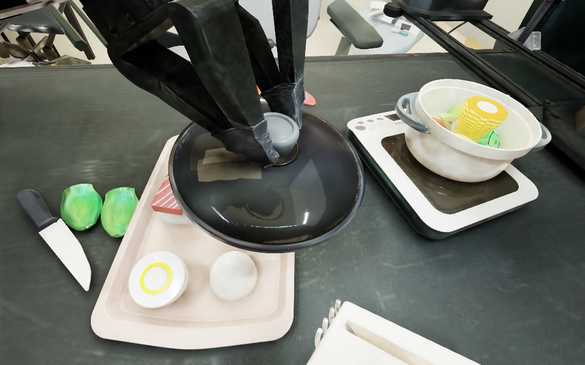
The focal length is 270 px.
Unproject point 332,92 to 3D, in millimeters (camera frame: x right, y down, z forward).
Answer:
(64, -145, 434)

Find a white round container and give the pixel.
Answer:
(448, 145)

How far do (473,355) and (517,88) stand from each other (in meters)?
0.457

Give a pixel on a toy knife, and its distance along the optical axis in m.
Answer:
(57,230), 0.240 m

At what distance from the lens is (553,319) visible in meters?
0.234

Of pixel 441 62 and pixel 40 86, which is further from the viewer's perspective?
pixel 441 62

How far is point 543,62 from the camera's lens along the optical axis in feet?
1.820

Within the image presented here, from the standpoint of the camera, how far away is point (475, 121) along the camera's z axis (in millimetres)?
256

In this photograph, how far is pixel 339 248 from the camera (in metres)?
0.261

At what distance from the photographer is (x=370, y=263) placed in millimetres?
254

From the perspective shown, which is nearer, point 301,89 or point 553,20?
point 301,89

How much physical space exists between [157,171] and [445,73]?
523 mm

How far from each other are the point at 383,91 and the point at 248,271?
1.225ft

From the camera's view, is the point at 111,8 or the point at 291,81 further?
the point at 291,81

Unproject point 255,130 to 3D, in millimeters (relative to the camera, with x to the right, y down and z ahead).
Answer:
(-16, -22, 116)

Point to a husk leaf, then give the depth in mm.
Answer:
[78,209], 253 mm

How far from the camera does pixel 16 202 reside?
0.867 ft

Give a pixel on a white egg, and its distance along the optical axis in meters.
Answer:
(162,288), 0.195 meters

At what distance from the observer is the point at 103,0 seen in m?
0.085

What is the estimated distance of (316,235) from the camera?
137mm

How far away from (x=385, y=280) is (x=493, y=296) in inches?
3.87
